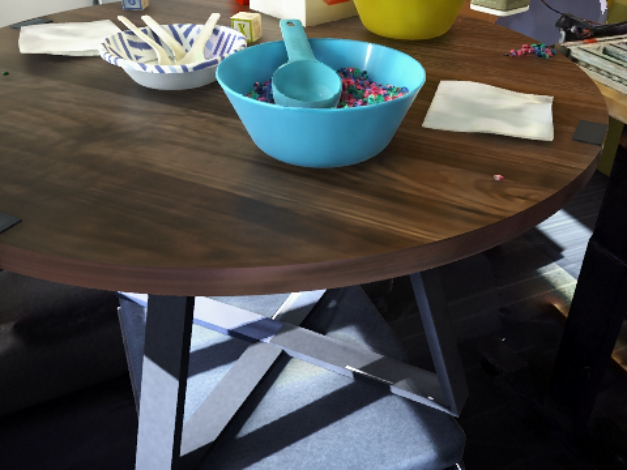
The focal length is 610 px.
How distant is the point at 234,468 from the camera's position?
2.531ft

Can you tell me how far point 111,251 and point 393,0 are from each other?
0.514 m

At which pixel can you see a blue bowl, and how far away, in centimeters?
(321,128), 45.8 centimeters

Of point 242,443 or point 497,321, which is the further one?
point 497,321

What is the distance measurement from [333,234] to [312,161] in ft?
0.288

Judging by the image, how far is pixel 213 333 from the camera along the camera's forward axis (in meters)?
0.973

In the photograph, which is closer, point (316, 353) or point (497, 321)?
point (316, 353)

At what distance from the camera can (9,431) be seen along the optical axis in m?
1.583

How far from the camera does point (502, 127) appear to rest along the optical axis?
56.4cm

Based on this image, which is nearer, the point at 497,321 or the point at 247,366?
the point at 247,366

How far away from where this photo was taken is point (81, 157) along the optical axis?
1.734 feet

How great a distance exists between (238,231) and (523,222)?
216 mm

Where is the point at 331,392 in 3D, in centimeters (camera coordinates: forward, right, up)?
(86.7, 2.6, -22.4)

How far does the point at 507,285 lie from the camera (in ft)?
6.653

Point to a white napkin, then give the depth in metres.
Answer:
(453,99), 0.628 metres

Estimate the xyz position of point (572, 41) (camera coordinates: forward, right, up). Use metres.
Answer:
(1.177, 0.515, 0.385)

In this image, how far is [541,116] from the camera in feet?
1.878

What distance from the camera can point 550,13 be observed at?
223.2cm

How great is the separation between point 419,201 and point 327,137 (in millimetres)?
86

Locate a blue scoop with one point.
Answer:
[314,89]
